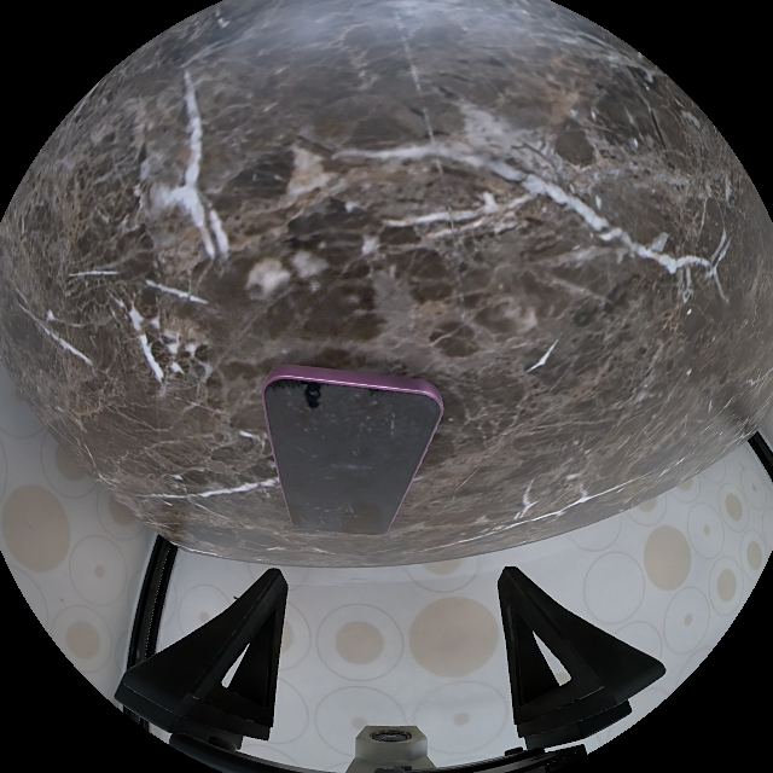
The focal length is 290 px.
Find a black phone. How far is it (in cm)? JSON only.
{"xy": [361, 454], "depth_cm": 12.8}
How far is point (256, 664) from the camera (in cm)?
6.5
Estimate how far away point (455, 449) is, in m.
0.145
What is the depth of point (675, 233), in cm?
6.7
